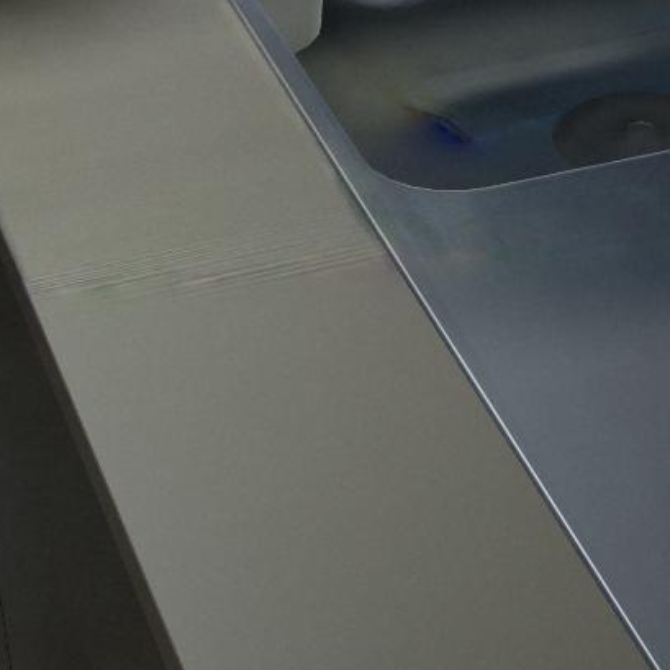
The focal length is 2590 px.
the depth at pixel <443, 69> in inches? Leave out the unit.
48.9
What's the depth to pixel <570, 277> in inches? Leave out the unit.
33.1
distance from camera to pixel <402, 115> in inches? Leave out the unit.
47.6
